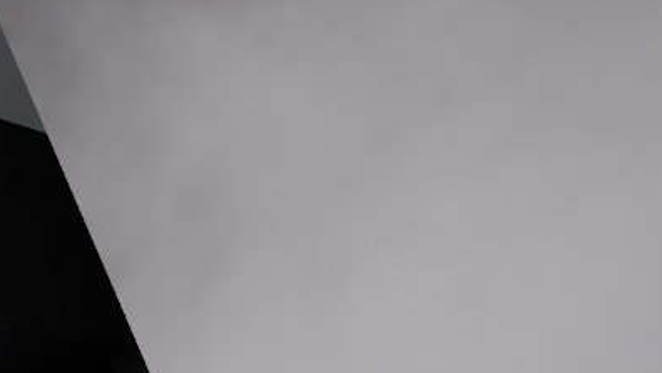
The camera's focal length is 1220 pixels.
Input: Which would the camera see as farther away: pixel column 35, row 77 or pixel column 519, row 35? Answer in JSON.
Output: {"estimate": "pixel column 35, row 77"}
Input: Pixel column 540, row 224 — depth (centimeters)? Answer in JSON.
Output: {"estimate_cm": 33.4}
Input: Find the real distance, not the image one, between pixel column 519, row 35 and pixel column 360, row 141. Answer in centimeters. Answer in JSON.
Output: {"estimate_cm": 5.7}
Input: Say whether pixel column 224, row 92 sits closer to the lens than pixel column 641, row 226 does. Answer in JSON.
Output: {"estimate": false}
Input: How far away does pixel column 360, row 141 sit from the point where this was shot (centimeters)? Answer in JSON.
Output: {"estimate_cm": 36.9}
